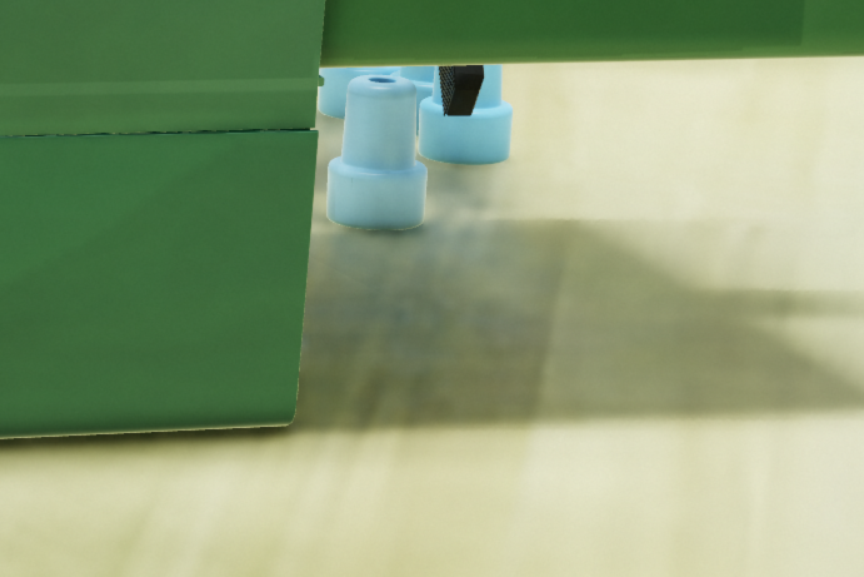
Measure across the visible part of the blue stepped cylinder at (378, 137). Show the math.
Physical span ≈ 4.2 cm
Endpoints: (375, 230), (381, 75)
Span in pixels = √((381 - 375)² + (230 - 75)²) = 155 px
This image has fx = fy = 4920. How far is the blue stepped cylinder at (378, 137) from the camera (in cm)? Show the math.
Depth = focal length · physical span / span in pixels = 4920 · 4.2 / 155 = 133.3 cm
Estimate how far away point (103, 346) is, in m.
1.079
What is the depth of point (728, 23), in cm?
112.0
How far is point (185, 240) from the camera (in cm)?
108.0
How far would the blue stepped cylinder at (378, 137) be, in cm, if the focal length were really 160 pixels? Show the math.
Depth = focal length · physical span / span in pixels = 160 · 4.2 / 155 = 4.3 cm
